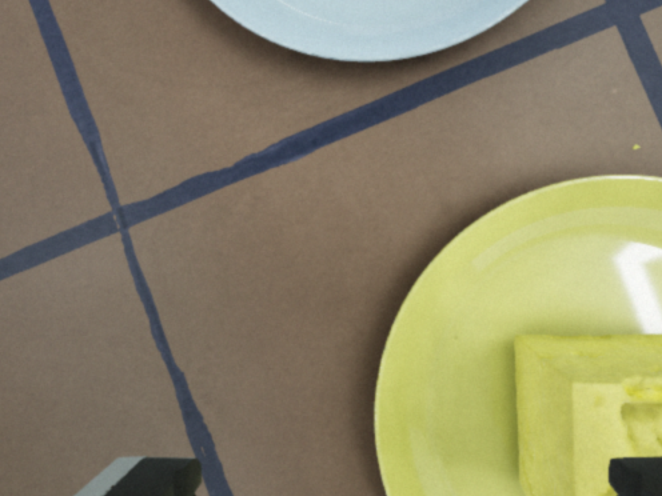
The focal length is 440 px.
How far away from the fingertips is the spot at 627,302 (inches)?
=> 5.5
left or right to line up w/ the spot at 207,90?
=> left
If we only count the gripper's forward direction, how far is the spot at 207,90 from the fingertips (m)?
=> 0.109
